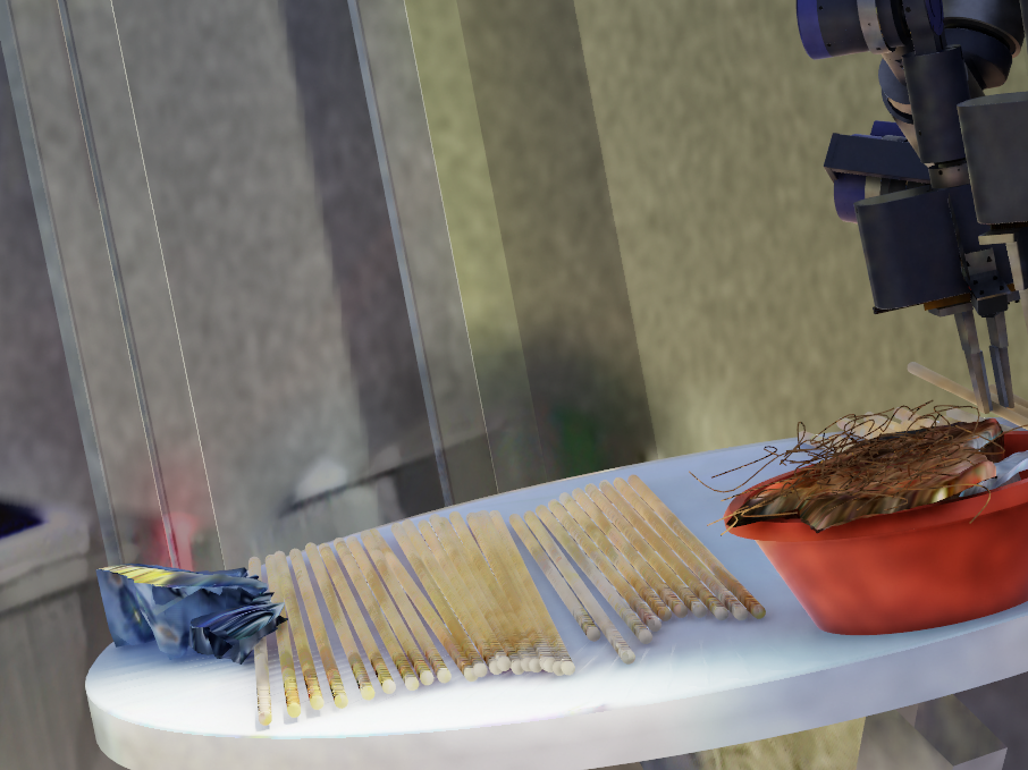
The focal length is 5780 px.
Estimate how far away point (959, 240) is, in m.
4.437
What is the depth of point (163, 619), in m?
4.293
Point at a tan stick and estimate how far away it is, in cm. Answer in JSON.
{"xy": [553, 504], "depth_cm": 460.5}
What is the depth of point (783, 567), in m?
3.971
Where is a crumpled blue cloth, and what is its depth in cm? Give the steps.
Pixel: (160, 611)
Edges: (178, 657), (181, 569)
Apparent span = sqrt((181 - 178)^2 + (657 - 569)^2) = 88 px
Real span ≈ 6.6 cm
Distance = focal length * real span / apparent span = 5780 * 6.6 / 88 = 433.5 cm
